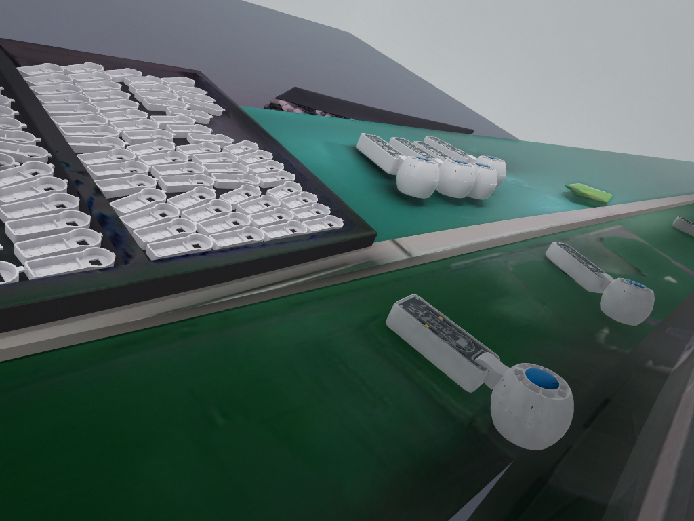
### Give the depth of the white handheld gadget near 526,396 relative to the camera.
around 356 millimetres

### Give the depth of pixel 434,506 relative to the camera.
around 309 millimetres

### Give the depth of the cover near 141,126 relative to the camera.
around 525 millimetres

